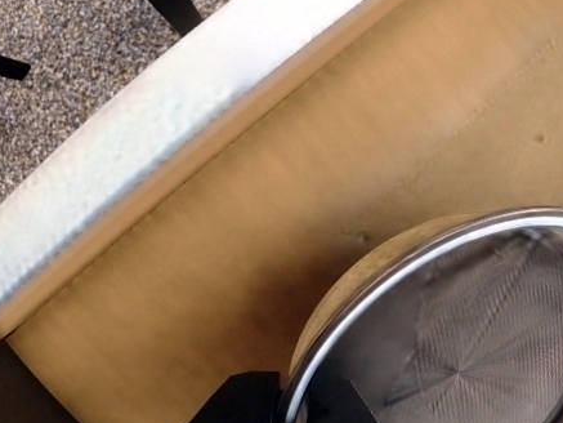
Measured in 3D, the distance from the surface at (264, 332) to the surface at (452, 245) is 0.097 m.
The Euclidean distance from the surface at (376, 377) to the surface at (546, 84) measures 0.120 m.
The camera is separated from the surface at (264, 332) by 0.160 m.
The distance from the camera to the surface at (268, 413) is 0.078 m.
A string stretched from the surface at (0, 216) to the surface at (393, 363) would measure 0.093 m.
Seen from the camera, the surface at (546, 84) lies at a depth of 0.149 m.
